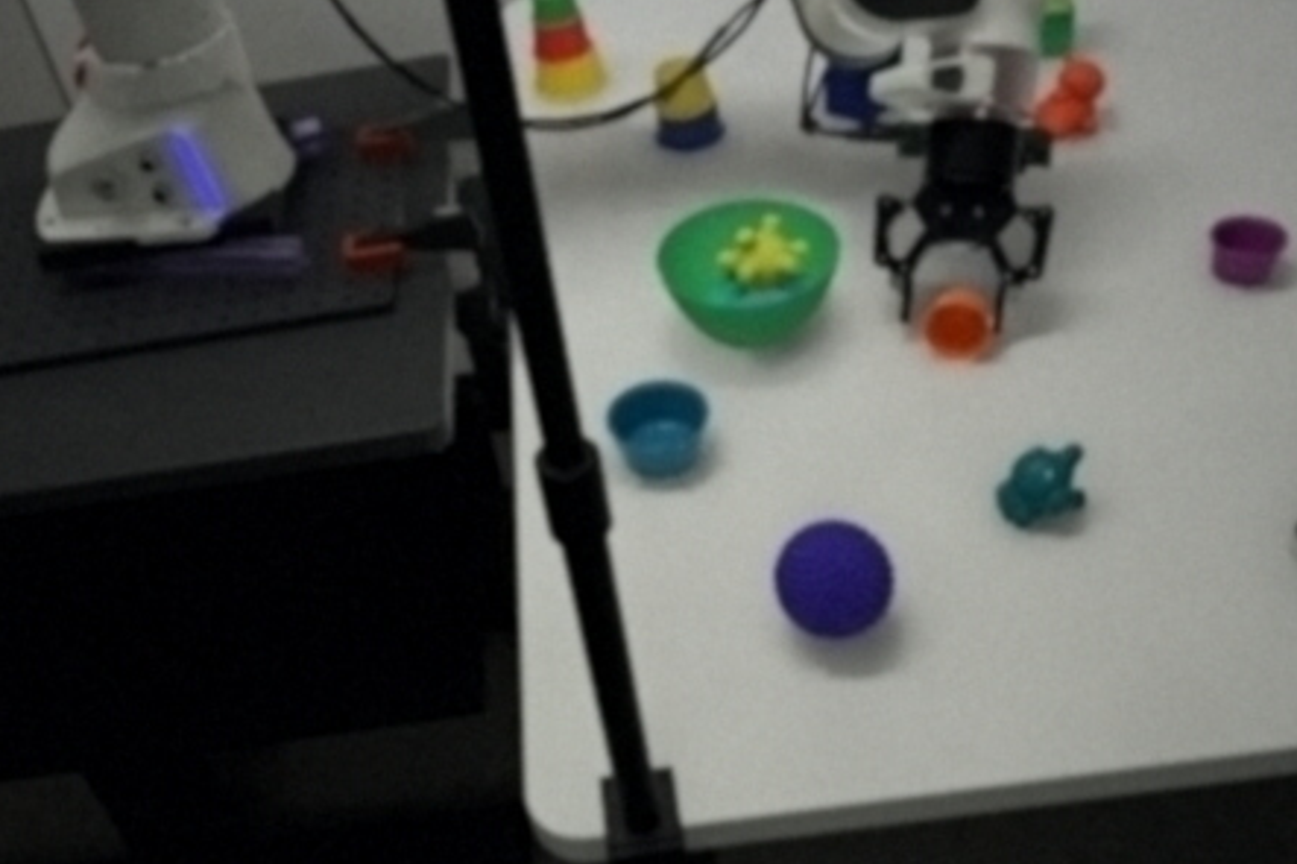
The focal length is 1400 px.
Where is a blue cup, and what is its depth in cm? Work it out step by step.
Location: (660, 440)
Edge pixels: (606, 429), (704, 429)
Size in pixels = 704 - 606 = 98 px
Actual size ≈ 8.2 cm
Distance from the camera = focal length * actual size / size in pixels = 1400 * 8.2 / 98 = 117.1 cm
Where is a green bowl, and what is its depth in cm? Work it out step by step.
Location: (742, 323)
Edge pixels: (658, 273), (833, 273)
Size in pixels = 833 - 658 = 175 px
Actual size ≈ 15.2 cm
Distance from the camera = focal length * actual size / size in pixels = 1400 * 15.2 / 175 = 121.6 cm
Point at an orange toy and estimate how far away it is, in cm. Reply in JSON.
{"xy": [1058, 115], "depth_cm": 134.1}
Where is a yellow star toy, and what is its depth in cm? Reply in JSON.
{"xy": [753, 267], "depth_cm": 116.5}
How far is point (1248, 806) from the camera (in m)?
1.504
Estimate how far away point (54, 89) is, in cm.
183.9
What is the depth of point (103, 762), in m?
1.314
